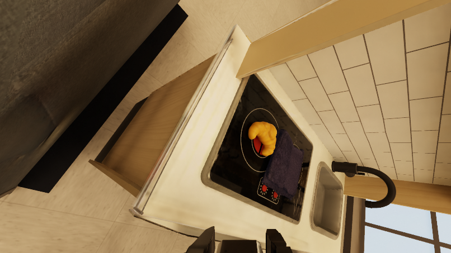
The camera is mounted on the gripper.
**Give me the range from the camera to the yellow croissant. In cm, please. Use a full sentence.**
The camera's distance to the yellow croissant comes out to 26.3 cm.

**Check: the yellow croissant lies to the left of the end effector? True or false?**
false

**What is the fingertip distance to the purple cloth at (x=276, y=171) in cm? Use a full sentence.**
The distance from the fingertips to the purple cloth is 12.8 cm.

**How far sideways must you move the gripper to be aligned with the point at (x=262, y=103) in cm? Use a full sentence.**
I need to move sideways to line up with the point at (x=262, y=103), and the move is 3.4 cm right.

**In the gripper's camera frame: up or down to point at the yellow croissant? Use a full sentence.**
To be aimed dead at the yellow croissant, I should move in my camera view up.

